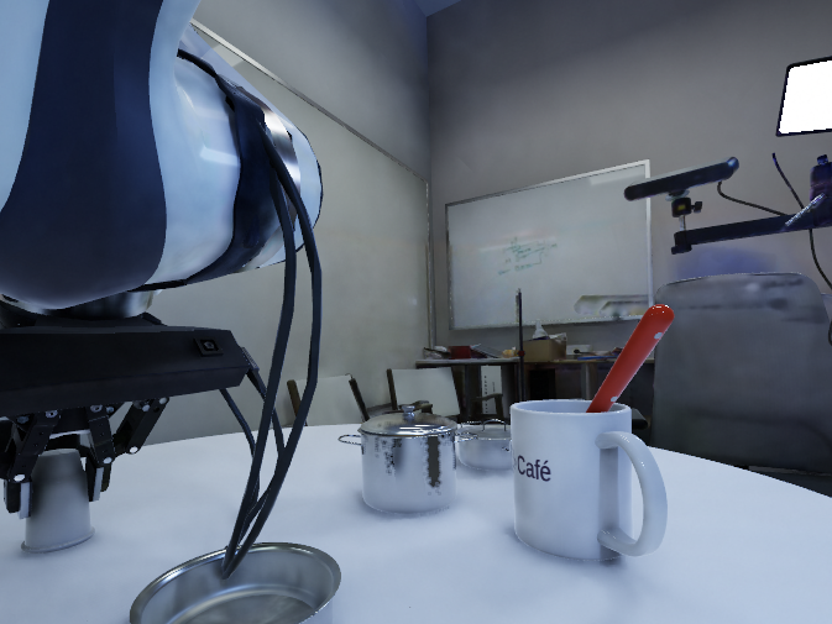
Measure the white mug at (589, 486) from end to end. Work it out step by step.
True size ≈ 12.1 cm
Endpoints: (586, 400), (592, 560)
Size in the image = √((592 - 586)² + (560 - 400)²) = 160 px
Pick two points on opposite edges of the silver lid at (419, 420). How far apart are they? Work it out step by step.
True size ≈ 8.1 cm
Endpoints: (367, 420), (452, 420)
Size in the image = 452 - 367 = 85 px
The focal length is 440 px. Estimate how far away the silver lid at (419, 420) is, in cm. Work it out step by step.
Depth = focal length × true size / size in the image = 440 × 8.1 / 85 = 41.9 cm
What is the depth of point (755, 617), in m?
0.226
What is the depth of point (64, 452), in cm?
34.5
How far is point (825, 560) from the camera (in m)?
0.282
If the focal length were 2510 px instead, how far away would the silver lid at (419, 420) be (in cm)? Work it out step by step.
Depth = focal length × true size / size in the image = 2510 × 8.1 / 85 = 239.2 cm
